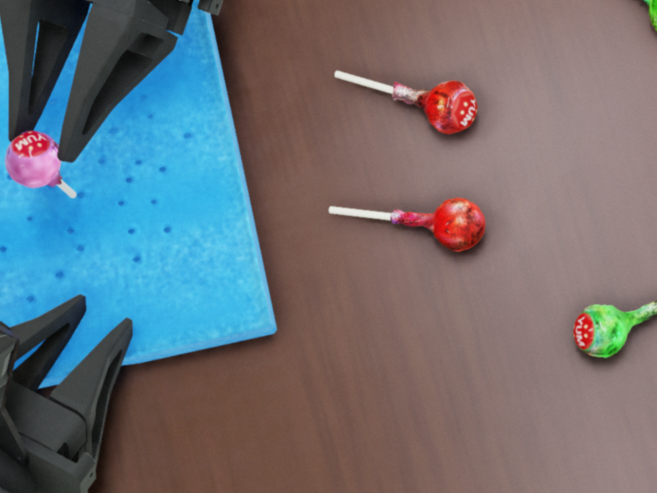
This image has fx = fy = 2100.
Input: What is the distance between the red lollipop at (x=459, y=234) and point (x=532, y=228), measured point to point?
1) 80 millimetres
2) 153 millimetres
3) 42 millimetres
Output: 3) 42 millimetres
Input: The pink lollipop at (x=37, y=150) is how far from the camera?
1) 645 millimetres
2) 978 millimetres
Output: 2) 978 millimetres
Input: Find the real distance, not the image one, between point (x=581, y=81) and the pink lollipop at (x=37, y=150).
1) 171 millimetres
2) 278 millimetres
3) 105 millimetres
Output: 2) 278 millimetres
